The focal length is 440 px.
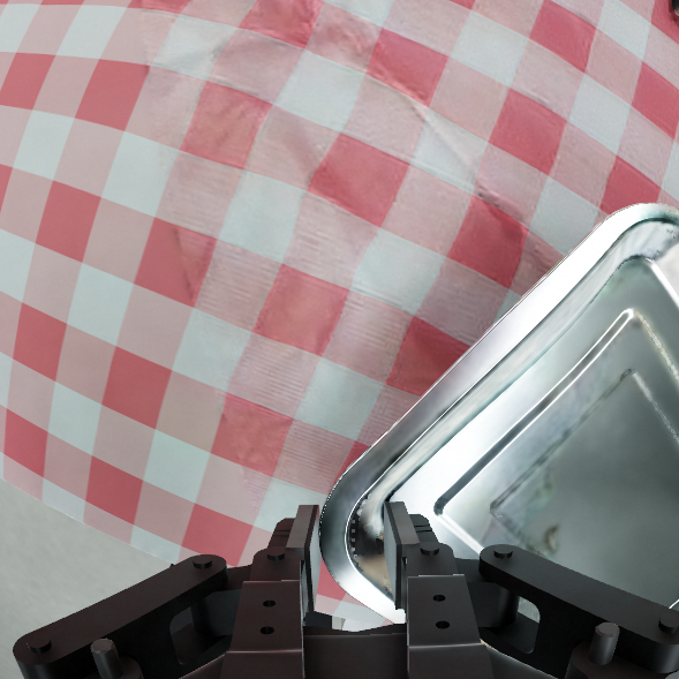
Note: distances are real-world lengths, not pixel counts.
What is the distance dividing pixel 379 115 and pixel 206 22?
0.300 ft

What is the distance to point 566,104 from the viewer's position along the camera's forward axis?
0.166m

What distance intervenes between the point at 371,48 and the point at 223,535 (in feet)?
0.788

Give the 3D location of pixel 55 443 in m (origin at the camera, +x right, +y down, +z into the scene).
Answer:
(-0.150, 0.053, 0.197)

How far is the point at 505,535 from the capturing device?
0.151 meters

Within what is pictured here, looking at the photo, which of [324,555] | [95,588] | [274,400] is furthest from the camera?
[95,588]

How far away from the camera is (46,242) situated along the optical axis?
177mm

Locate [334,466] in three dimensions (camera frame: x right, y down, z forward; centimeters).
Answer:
(-0.2, 5.8, 19.8)

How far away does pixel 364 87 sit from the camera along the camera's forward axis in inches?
6.56

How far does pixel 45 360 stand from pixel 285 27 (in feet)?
0.634

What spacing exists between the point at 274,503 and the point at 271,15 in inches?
8.91

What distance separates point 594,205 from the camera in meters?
0.175

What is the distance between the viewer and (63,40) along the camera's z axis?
0.516 feet

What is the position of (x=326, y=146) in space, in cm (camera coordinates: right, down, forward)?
(-0.5, -7.9, 17.2)

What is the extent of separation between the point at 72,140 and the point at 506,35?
20.6 centimetres

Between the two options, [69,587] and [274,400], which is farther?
[69,587]

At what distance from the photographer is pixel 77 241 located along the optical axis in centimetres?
17.8

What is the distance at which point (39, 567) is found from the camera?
41.54 inches

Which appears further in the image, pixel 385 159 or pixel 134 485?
pixel 134 485

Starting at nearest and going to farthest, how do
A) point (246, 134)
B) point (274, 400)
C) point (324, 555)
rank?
point (324, 555), point (246, 134), point (274, 400)

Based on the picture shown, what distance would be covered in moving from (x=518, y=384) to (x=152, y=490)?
6.95 inches

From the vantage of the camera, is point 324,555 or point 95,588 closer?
point 324,555

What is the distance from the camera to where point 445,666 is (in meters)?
0.050
